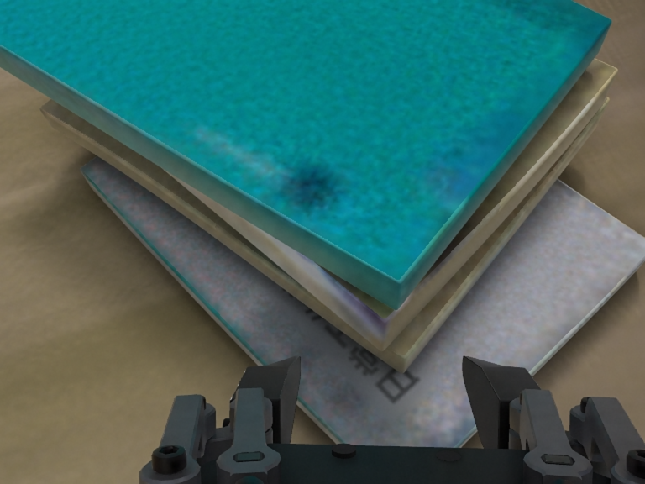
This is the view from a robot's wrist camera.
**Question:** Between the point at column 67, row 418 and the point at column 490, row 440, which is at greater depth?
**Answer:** the point at column 67, row 418

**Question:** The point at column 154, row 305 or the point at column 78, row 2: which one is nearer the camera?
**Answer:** the point at column 78, row 2

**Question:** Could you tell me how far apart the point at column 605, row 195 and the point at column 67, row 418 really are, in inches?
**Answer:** about 9.7 in

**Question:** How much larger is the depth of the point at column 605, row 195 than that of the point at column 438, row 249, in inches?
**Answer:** about 3.9 in

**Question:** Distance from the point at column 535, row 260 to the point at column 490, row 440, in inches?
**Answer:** about 4.5 in

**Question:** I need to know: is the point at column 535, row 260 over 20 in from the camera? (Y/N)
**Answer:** N

